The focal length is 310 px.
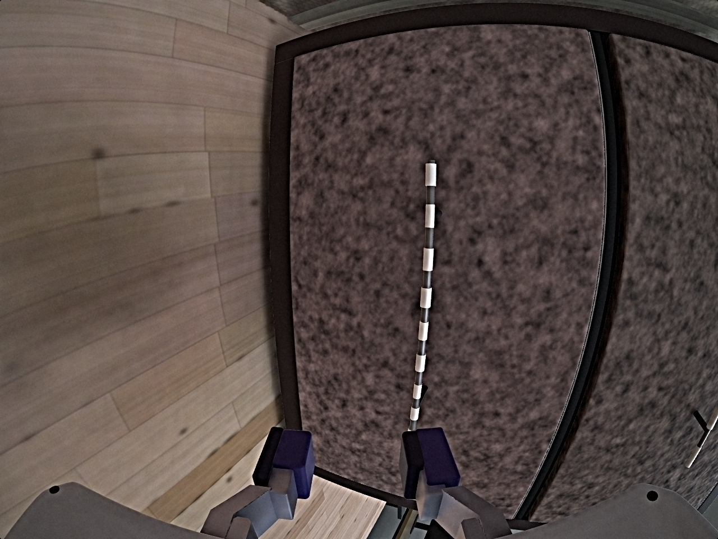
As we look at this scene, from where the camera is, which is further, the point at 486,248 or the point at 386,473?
the point at 386,473

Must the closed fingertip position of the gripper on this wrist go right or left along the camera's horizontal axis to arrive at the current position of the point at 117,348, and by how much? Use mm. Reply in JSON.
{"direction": "left", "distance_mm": 141}

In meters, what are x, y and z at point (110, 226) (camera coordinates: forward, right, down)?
(0.132, -0.138, -0.024)

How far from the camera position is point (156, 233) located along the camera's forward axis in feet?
0.528

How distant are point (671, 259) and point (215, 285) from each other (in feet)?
0.997

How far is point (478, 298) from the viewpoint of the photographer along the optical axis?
174 millimetres

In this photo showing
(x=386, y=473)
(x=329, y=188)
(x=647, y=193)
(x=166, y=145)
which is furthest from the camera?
(x=386, y=473)

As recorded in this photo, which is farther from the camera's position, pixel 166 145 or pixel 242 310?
pixel 242 310

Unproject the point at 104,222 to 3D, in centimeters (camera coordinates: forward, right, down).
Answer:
(12.7, -14.0, -2.6)

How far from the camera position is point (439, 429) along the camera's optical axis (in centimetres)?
11.0

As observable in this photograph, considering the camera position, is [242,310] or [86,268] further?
[242,310]

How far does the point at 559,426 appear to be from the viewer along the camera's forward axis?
16.1 centimetres

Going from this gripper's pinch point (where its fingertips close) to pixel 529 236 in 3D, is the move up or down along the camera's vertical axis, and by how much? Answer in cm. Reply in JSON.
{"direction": "up", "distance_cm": 9.3}

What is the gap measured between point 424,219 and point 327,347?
120 millimetres

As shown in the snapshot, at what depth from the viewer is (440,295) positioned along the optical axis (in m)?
0.184

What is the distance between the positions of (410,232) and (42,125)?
0.720ft

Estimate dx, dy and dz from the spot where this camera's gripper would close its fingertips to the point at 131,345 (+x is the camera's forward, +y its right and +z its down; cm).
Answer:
(3.4, -13.7, -2.8)

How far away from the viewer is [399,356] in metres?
0.204

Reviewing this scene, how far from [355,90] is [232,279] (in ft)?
0.541

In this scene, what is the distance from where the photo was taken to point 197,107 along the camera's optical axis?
17.1cm

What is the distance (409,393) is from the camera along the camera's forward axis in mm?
206

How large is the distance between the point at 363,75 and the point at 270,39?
118mm

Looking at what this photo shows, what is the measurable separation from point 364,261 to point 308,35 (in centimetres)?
18.4

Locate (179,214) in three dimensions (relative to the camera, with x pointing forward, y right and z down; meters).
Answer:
(0.175, -0.116, -0.036)

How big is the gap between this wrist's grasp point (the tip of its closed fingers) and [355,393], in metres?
0.114

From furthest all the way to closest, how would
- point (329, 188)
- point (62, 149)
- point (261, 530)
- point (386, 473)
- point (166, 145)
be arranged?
point (386, 473) → point (329, 188) → point (166, 145) → point (62, 149) → point (261, 530)

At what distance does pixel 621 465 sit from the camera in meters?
0.138
